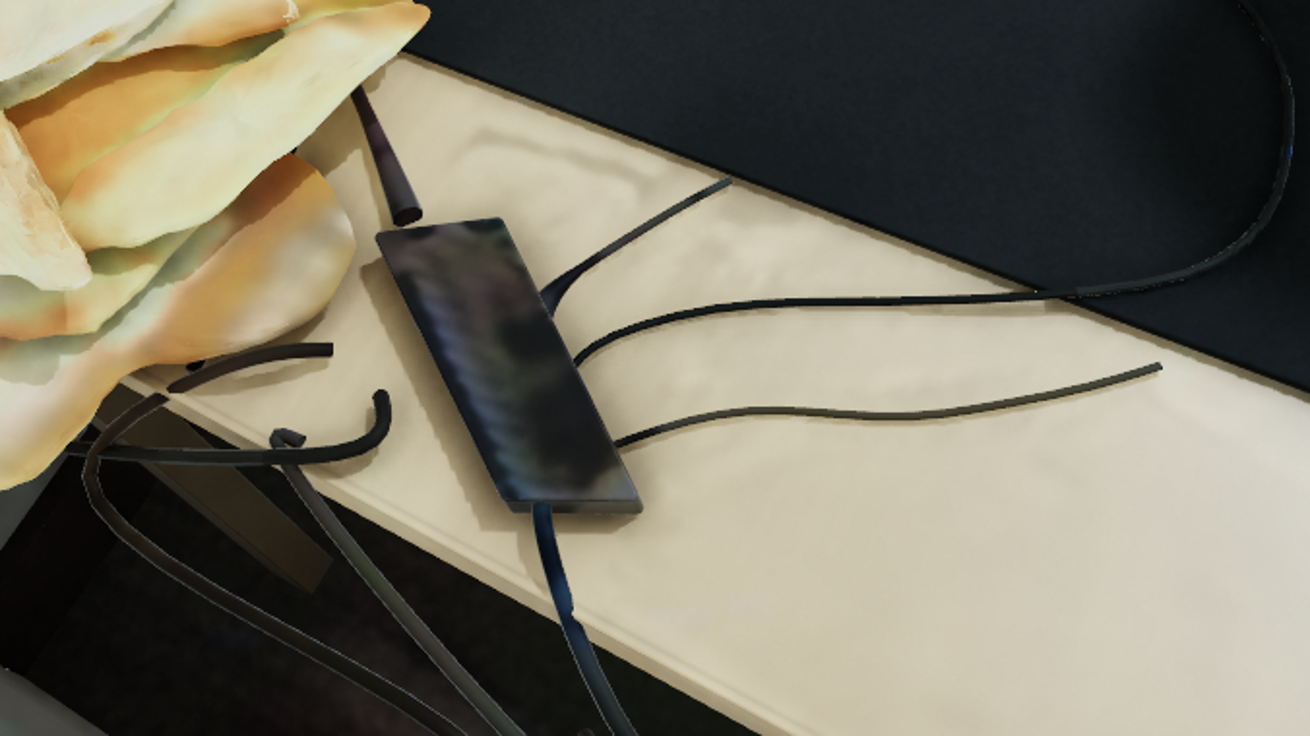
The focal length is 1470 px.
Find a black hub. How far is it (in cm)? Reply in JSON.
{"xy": [572, 444], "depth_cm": 40.0}
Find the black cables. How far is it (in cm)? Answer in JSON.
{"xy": [140, 452], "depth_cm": 46.5}
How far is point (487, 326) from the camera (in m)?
0.425
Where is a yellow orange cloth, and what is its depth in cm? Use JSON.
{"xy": [161, 206], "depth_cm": 43.5}
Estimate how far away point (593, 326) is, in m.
0.432
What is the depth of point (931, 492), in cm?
38.5
